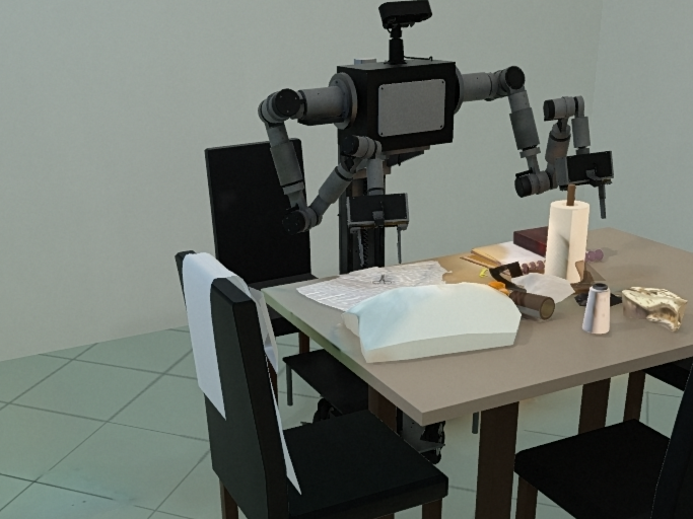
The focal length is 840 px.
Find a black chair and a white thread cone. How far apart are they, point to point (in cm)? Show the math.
Black chair: pixel (362, 467), depth ~ 203.0 cm
White thread cone: pixel (598, 304), depth ~ 189.3 cm
Offset in the image plane ~ 64.5 cm
Depth offset = 203.0 - 189.3 = 13.7 cm
Distance = sqrt(offset in the image plane**2 + depth offset**2) = sqrt(64.5**2 + 13.7**2) = 65.9 cm
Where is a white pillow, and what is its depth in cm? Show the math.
Location: (464, 318)
Edge pixels: (351, 330), (517, 307)
Size in the image = sqrt((517 - 351)**2 + (330 - 307)**2) = 168 px
Real size ~ 38.7 cm
Depth = focal length * real size / size in the image = 840 * 38.7 / 168 = 193.5 cm
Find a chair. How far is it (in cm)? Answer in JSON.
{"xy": [644, 497], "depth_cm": 186.4}
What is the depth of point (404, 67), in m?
2.329
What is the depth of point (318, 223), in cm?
243.6
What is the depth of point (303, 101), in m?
2.274
